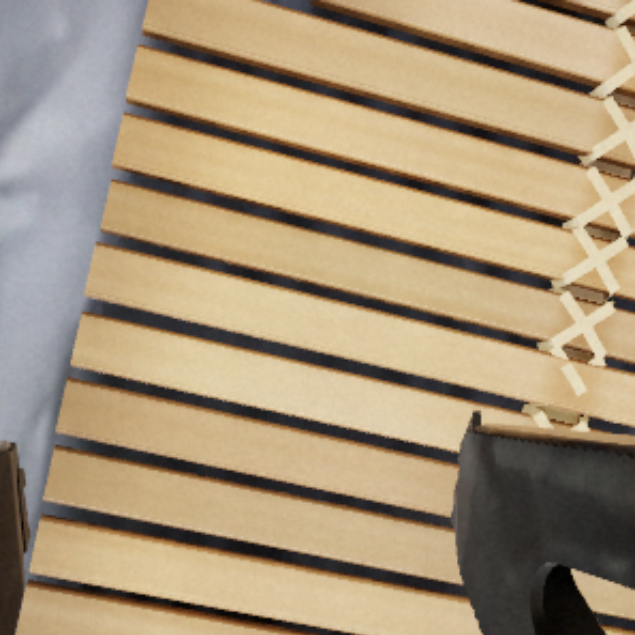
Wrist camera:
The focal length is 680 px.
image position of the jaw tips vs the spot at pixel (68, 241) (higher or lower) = lower
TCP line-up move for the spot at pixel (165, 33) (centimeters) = left 1.6 and up 6.0
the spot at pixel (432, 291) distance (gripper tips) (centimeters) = 11.6
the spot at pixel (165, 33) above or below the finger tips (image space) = above
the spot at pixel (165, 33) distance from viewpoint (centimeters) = 16.7
